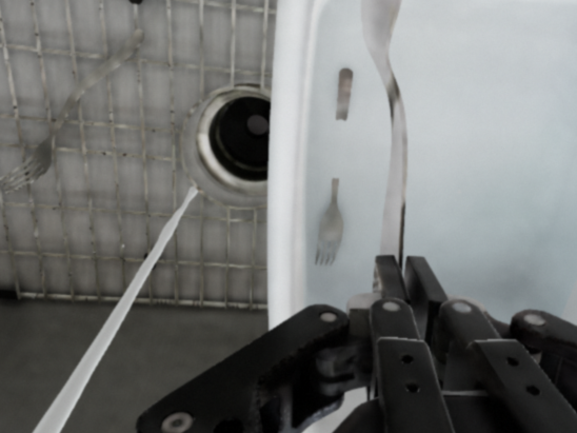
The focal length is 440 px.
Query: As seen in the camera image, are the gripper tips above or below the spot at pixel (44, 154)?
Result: below
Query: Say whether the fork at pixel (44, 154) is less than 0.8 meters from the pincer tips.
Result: yes
